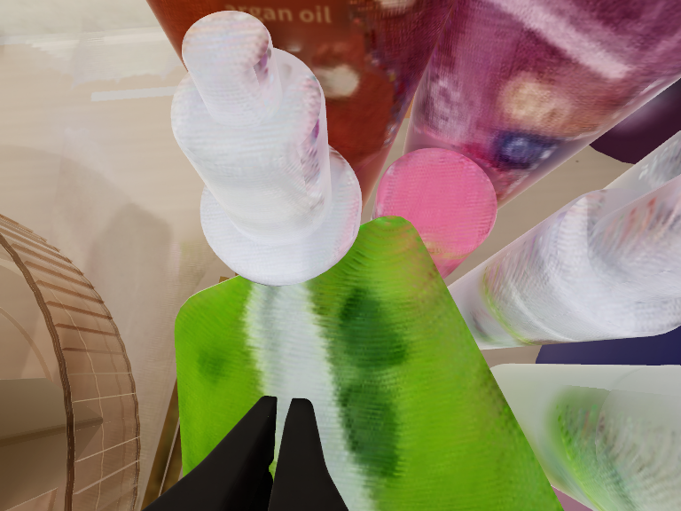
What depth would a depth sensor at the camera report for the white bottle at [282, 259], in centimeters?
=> Approx. 9.2 centimeters
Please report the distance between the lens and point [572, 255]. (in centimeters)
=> Approx. 7.7 centimeters
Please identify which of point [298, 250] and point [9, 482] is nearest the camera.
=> Point [298, 250]
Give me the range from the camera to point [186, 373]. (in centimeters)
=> Approx. 9.7 centimeters
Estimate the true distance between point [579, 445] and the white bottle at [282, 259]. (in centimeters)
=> Approx. 8.5 centimeters
